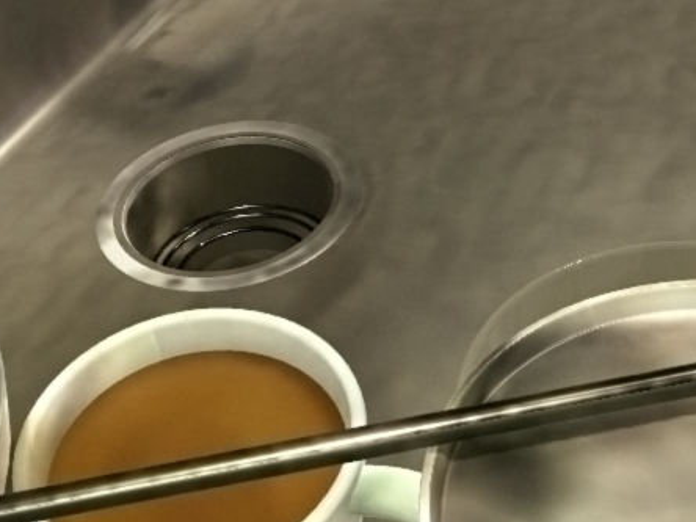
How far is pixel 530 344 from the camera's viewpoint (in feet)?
0.66

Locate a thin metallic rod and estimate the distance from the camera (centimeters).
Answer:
[184,482], 17.7 centimeters

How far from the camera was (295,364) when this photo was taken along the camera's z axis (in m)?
0.29

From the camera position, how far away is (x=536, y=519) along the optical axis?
176 mm

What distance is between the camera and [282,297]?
0.40 m

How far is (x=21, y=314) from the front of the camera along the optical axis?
0.41 metres

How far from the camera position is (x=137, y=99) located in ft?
1.67

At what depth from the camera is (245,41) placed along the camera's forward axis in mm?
538

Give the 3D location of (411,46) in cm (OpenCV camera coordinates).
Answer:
(2.8, -9.9, 51.5)

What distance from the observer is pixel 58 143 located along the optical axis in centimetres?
49.0
